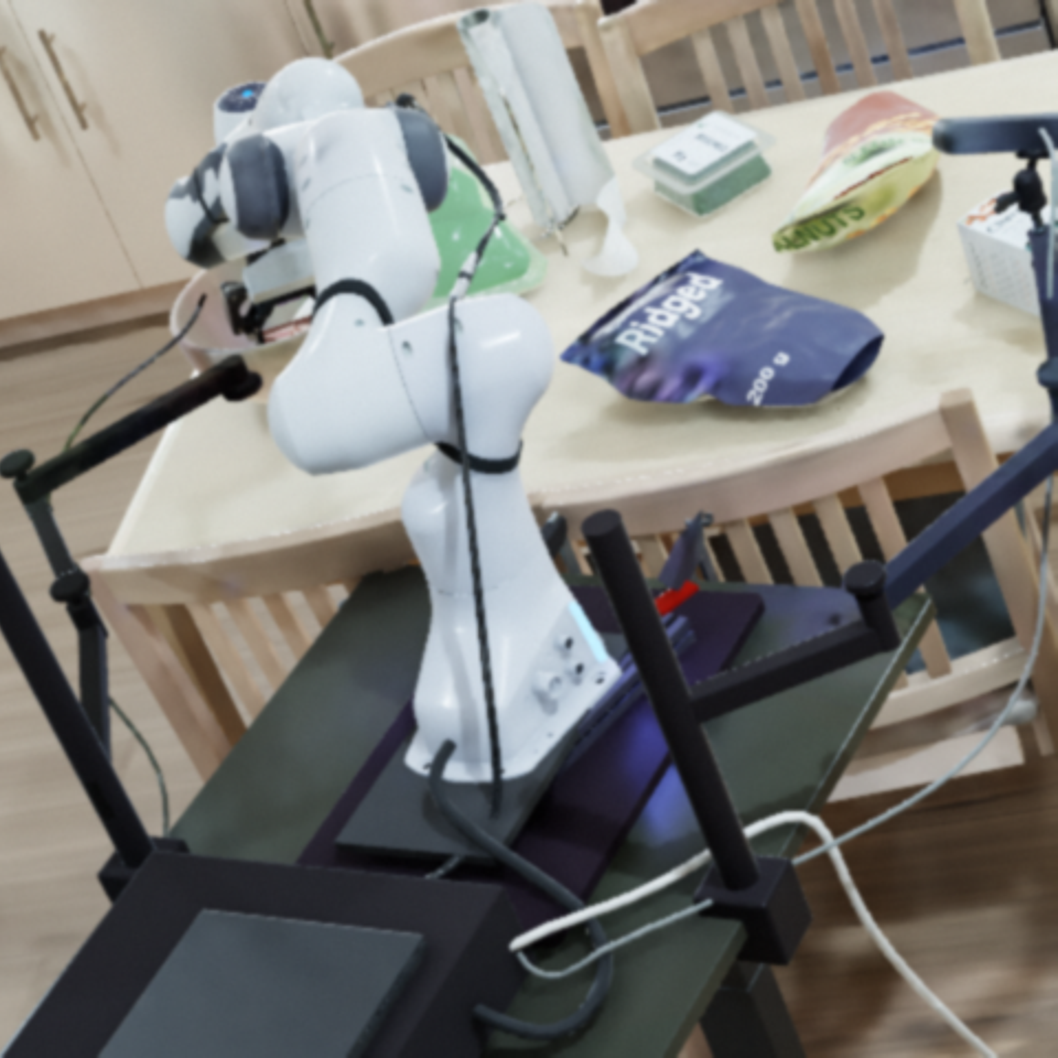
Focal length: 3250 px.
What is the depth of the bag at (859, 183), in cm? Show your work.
Real span ~ 10.1 cm
Edge pixels: (819, 163), (901, 205)
Span in pixels = sqrt((901 - 819)**2 + (205 - 163)**2) = 92 px
Distance = focal length * real span / span in pixels = 3250 * 10.1 / 92 = 356.8 cm
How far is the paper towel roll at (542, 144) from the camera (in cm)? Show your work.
Real span ~ 11.3 cm
Edge pixels: (509, 158), (594, 123)
Span in pixels = sqrt((594 - 509)**2 + (158 - 123)**2) = 92 px
Distance = focal length * real span / span in pixels = 3250 * 11.3 / 92 = 399.2 cm
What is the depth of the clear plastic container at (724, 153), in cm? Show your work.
Real span ~ 14.3 cm
Edge pixels: (659, 194), (764, 130)
Span in pixels = sqrt((764 - 659)**2 + (194 - 130)**2) = 123 px
Distance = focal length * real span / span in pixels = 3250 * 14.3 / 123 = 377.8 cm
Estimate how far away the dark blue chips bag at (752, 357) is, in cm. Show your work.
Real span ~ 26.3 cm
Edge pixels: (615, 305), (841, 392)
Span in pixels = sqrt((841 - 615)**2 + (392 - 305)**2) = 242 px
Distance = focal length * real span / span in pixels = 3250 * 26.3 / 242 = 353.2 cm
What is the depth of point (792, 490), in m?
3.116
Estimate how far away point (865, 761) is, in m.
3.427
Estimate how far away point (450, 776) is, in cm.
290.6
